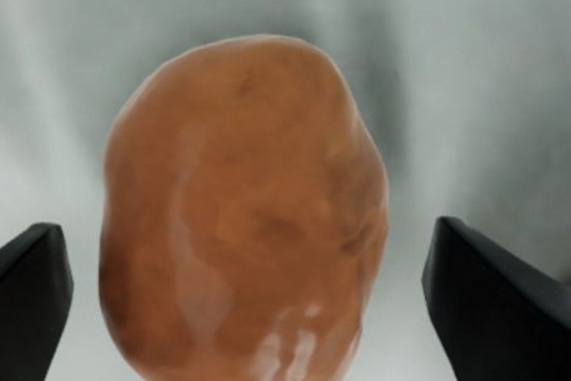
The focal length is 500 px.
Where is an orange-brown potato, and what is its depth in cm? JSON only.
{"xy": [193, 254], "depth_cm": 8.2}
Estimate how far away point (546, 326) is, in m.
0.067
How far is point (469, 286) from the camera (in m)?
0.097
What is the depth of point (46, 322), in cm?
10.6
